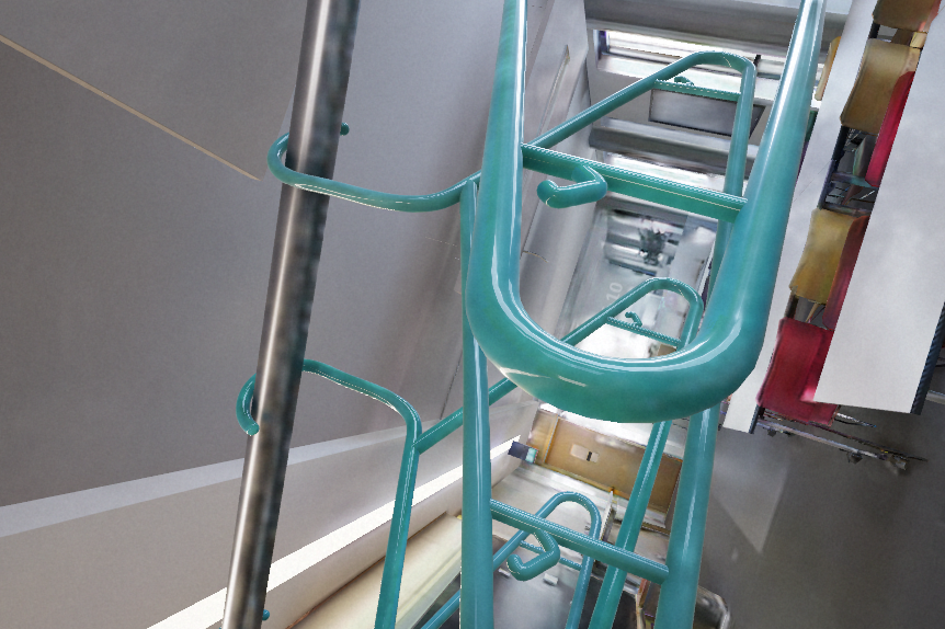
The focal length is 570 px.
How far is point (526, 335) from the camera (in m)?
0.081
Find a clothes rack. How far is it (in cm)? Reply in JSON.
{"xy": [281, 308], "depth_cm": 30.7}
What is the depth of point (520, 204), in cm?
11.1
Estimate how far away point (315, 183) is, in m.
0.269
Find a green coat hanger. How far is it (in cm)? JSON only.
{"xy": [476, 490], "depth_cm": 15.6}
